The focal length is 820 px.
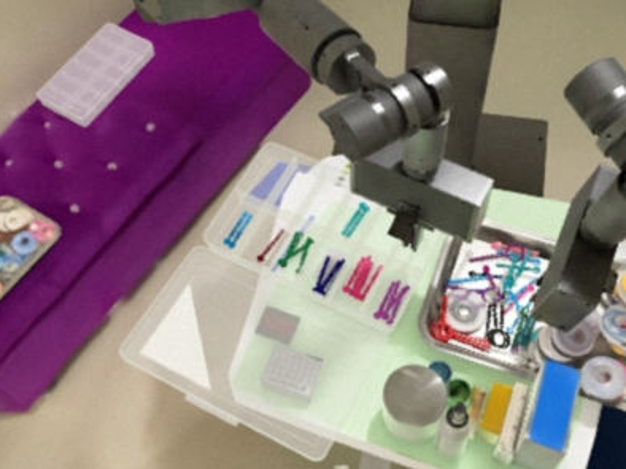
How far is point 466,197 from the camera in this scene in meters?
0.925

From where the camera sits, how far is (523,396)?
1.010 meters

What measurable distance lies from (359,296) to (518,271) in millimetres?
221

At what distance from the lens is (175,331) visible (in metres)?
1.096

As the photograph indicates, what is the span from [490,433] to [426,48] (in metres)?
0.699

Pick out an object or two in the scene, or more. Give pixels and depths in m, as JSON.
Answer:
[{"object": "elastic chain spool", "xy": [453, 318], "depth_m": 1.097}, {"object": "blue topped box", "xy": [550, 391], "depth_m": 0.945}, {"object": "shut storage box", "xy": [92, 86], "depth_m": 2.163}]

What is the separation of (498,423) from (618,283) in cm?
25.6

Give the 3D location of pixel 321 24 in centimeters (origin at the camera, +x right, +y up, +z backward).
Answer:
(0.9, 22.4, -87.0)

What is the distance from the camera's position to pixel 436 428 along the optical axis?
1.014m

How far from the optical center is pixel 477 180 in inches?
36.87

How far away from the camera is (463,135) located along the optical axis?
5.263 ft

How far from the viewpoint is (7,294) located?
191.1 centimetres

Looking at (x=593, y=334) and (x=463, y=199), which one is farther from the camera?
(x=593, y=334)

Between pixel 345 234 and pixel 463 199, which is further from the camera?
pixel 345 234

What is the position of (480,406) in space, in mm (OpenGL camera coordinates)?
(210, -215, -1033)

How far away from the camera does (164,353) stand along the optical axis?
1.079 meters

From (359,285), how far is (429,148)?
30.5 cm

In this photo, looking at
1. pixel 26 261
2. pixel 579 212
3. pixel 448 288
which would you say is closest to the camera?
pixel 579 212
